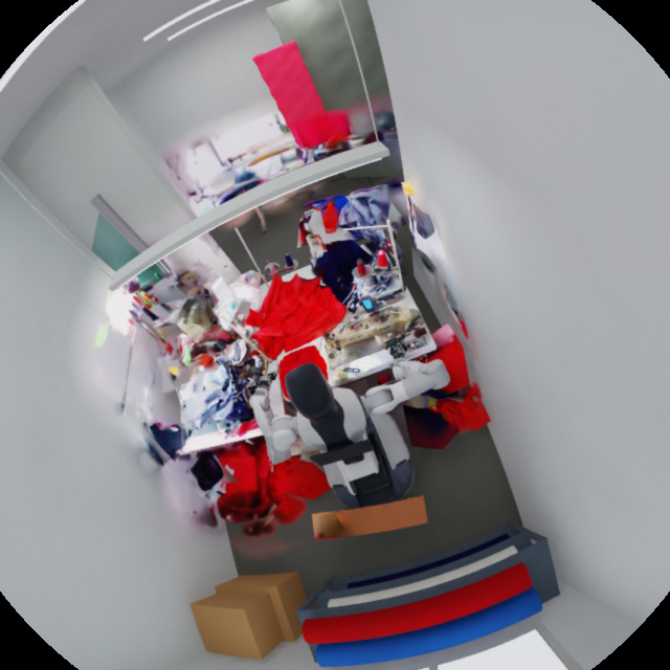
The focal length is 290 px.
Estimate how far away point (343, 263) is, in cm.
207.8
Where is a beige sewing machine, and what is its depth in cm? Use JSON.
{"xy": [358, 334], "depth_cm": 165.2}
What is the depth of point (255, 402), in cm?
151.4
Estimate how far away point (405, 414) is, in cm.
196.3
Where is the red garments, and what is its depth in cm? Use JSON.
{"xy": [272, 303], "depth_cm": 194.7}
